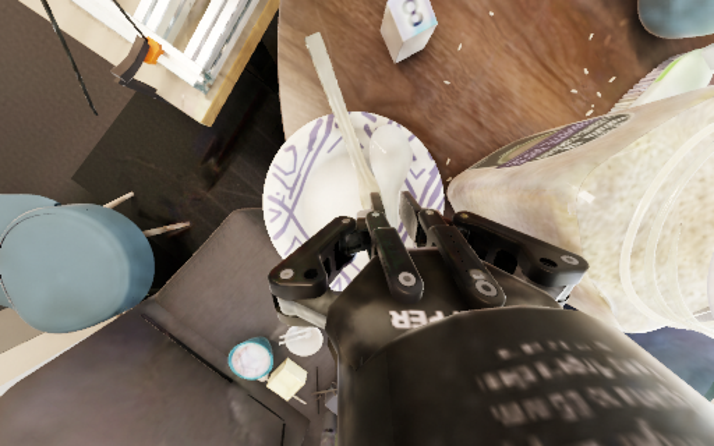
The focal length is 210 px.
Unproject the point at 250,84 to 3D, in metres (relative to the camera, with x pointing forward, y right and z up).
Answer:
(1.149, -0.584, 0.759)

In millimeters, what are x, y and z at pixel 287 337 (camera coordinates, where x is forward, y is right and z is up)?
(925, -304, -506)

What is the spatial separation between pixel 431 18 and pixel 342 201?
157mm

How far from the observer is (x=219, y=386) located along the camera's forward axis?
2.982ft

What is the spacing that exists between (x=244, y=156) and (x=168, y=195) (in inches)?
20.04

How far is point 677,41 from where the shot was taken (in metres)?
0.198

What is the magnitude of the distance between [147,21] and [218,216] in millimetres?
1066

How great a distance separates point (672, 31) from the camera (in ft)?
0.573

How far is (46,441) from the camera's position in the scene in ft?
1.939

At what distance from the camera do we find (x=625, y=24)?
0.193 m

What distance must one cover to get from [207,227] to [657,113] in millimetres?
1572

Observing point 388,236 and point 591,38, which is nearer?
point 388,236

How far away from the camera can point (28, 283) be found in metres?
0.814

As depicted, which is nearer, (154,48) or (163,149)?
(154,48)

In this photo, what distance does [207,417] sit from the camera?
826 millimetres

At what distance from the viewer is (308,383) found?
1.043 metres

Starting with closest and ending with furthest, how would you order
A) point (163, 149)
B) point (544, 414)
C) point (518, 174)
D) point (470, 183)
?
point (544, 414), point (518, 174), point (470, 183), point (163, 149)
